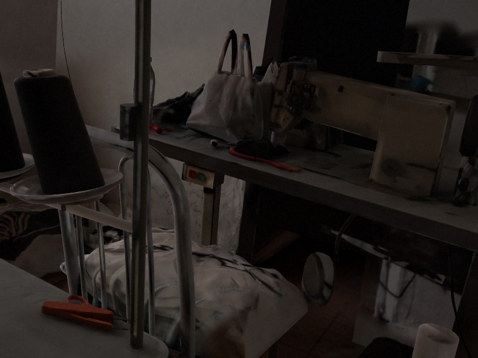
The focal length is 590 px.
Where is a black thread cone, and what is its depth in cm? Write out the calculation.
Position in the image: (62, 124)
Edges: (27, 138), (84, 123)
Apparent size = √((84 − 27)² + (138 − 123)²) = 59 px
True size ≈ 6.5 cm
Depth = focal length × true size / apparent size = 590 × 6.5 / 59 = 65.0 cm
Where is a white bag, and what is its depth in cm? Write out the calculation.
Position in the image: (214, 110)
Edges: (221, 139), (250, 47)
Apparent size = √((250 − 221)² + (139 − 47)²) = 96 px
True size ≈ 27.8 cm
Depth = focal length × true size / apparent size = 590 × 27.8 / 96 = 170.9 cm
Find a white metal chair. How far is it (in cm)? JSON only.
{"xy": [188, 314], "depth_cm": 121.6}
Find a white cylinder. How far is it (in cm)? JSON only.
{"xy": [436, 337], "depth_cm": 106.9}
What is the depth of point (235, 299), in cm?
133.2
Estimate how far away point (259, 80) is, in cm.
184.0
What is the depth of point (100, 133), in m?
1.172
